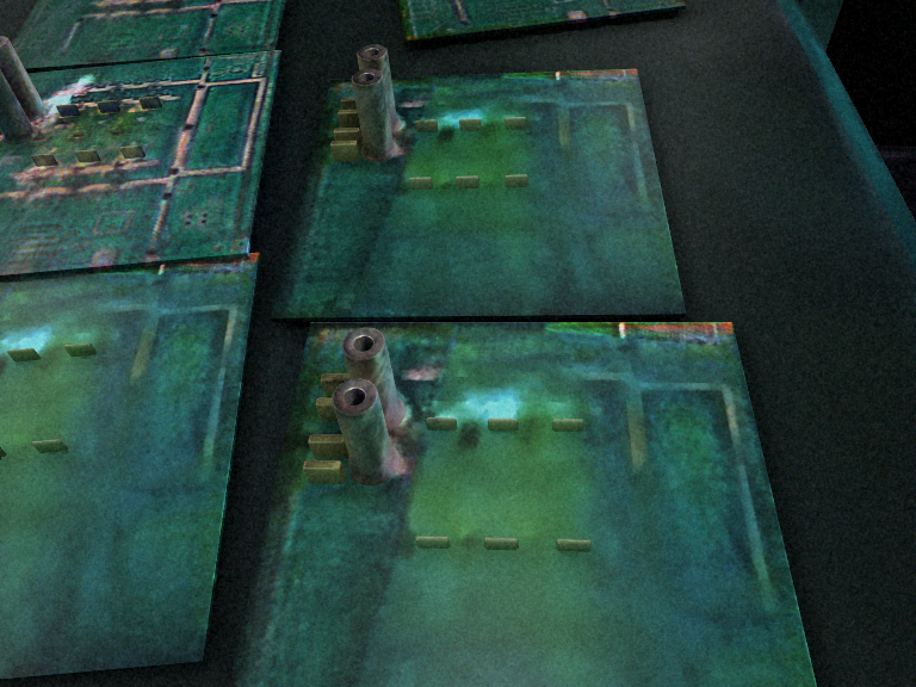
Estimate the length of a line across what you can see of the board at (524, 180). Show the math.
Physical size ≈ 12.2 cm
Edges: (305, 183), (659, 179)
Apparent size = √((659 - 305)² + (183 - 179)²) = 354 px
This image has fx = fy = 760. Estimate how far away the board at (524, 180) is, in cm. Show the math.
Depth = focal length × physical size / apparent size = 760 × 12.2 / 354 = 26.2 cm
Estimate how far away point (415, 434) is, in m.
0.198
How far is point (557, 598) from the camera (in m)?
0.169
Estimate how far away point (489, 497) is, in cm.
18.6
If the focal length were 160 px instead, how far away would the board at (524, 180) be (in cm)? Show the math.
Depth = focal length × physical size / apparent size = 160 × 12.2 / 354 = 5.5 cm
